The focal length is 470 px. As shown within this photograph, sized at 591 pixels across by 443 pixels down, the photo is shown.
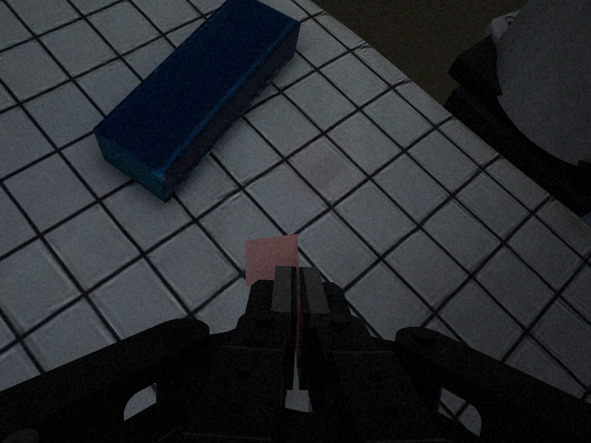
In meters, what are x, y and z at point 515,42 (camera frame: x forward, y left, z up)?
(0.363, -0.169, 0.137)

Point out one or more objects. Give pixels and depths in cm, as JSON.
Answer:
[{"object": "blue box", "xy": [156, 190], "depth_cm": 28.9}]

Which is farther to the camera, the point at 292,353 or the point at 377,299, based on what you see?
the point at 377,299

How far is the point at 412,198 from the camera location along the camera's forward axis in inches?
12.90

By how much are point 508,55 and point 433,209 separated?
0.481 feet

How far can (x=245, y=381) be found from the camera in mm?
78

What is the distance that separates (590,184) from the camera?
0.352m

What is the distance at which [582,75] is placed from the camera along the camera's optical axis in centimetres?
31.3

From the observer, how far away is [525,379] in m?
0.092

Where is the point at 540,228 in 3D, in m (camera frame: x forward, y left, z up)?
(0.333, -0.173, -0.005)

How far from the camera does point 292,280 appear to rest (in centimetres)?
13.9

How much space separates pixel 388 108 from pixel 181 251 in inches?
7.50

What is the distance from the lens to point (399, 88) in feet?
1.224

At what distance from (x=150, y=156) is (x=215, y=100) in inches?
2.26

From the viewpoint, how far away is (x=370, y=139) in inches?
13.59

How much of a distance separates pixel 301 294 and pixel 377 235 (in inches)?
7.47

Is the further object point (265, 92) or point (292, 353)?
point (265, 92)

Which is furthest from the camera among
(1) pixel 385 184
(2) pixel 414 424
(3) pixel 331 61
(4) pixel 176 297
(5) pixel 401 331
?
(3) pixel 331 61
